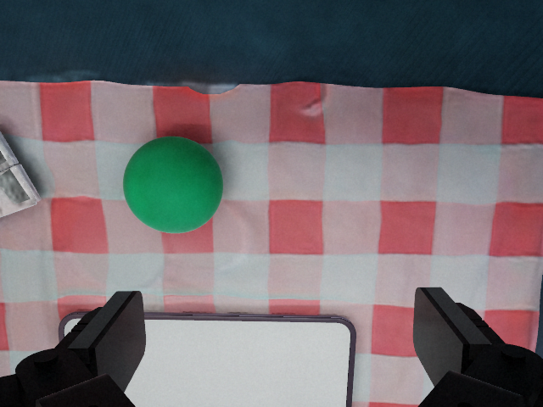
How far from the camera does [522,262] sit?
33.7cm

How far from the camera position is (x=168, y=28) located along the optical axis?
310mm

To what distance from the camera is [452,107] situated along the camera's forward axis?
319 millimetres

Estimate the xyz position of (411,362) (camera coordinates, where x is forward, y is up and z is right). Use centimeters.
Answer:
(35.4, -12.3, 10.9)

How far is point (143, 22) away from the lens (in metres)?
0.309

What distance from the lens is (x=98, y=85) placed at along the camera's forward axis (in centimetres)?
31.3

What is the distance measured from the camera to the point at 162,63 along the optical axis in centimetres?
31.5

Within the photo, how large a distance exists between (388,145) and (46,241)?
259mm

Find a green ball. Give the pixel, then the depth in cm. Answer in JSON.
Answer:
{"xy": [161, 189], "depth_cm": 27.1}

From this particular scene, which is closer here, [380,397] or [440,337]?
[440,337]

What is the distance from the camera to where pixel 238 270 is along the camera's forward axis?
1.128 feet

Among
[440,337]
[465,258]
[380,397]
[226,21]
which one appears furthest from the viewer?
[380,397]

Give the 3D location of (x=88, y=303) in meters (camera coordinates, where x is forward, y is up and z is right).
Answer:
(0.349, -0.077, -0.140)

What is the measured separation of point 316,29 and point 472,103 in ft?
0.394

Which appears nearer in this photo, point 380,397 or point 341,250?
point 341,250

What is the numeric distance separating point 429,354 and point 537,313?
0.268m

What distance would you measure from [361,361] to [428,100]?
0.204 metres

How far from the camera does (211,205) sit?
289 millimetres
